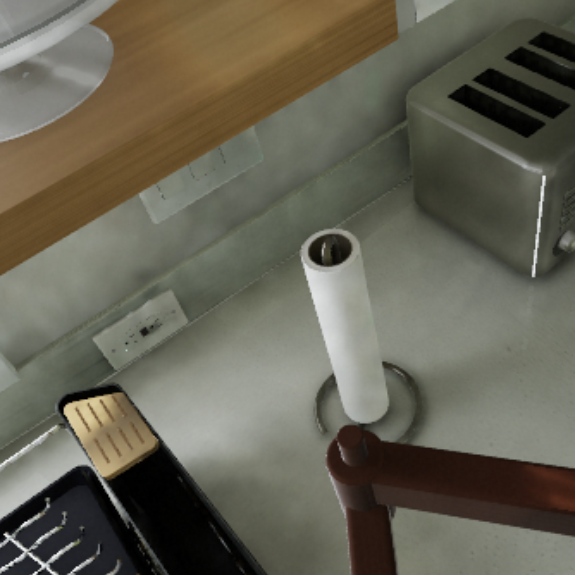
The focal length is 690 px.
Is the steel toaster located at <519, 97> out past 50 centimeters from the camera? Reply YES or NO.
Answer: YES.
The spot at <102, 279> or the cutlery caddy located at <121, 434>: which one is nearer the camera?
Answer: Going with the cutlery caddy located at <121, 434>.
What distance is there between the cutlery caddy located at <121, 434> and the steel toaster located at <519, 97>?
Answer: roughly 67.3 centimeters
Depth order question: does the spot at <331, 300> come after the spot at <16, 365> going away from the camera? Reply YES or NO.
Answer: NO.
Work out how far the spot at <73, 422> is from the camera's viewpoint.
Answer: Approximately 73.1 centimeters.
I want to know how far the spot at <310, 419> is from the camera.
Answer: The spot at <310, 419> sits about 88.6 centimeters away.
Which one's further back, the spot at <86, 267> or the spot at <104, 154>?
Answer: The spot at <86, 267>, it's more distant.
